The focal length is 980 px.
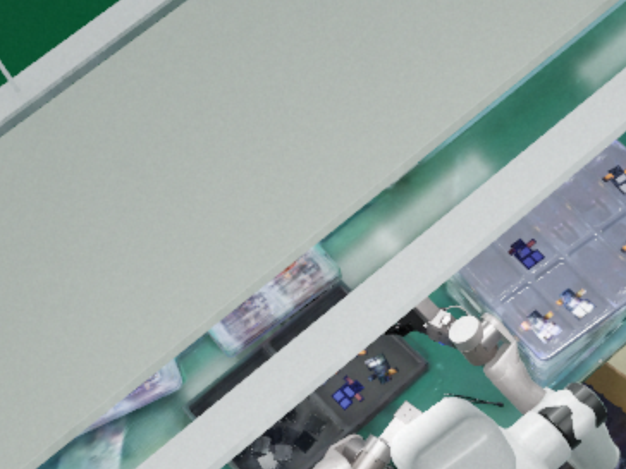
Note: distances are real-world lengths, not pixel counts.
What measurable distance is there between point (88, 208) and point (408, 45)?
0.586 meters

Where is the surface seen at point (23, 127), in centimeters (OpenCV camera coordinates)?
(-50.0, -18.4, 166.8)

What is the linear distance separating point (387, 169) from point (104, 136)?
0.485 metres

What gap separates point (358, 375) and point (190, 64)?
2.971 feet

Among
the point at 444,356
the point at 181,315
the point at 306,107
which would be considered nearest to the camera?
the point at 181,315

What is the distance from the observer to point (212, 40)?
1.696m

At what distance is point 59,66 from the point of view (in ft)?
5.973

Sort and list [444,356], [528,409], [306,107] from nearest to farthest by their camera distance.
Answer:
1. [306,107]
2. [528,409]
3. [444,356]

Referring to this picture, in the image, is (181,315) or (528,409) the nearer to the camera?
(181,315)

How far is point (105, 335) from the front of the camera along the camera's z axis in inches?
56.81

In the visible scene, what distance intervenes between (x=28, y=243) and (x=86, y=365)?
0.822ft

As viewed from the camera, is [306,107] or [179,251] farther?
[306,107]

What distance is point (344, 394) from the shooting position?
7.347 feet

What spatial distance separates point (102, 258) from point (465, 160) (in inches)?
49.19

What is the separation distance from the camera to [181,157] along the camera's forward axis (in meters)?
1.583

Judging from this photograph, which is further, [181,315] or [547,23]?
[547,23]

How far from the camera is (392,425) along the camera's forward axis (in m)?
1.985

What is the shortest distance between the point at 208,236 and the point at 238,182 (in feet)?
0.335

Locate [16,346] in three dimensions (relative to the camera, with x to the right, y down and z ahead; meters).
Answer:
(-0.451, 0.169, 1.458)

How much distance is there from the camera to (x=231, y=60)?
1.666m

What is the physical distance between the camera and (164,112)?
1.635 meters

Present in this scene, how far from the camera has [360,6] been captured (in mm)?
1679

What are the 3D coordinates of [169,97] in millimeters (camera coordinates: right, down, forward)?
(-243, -233, 1649)
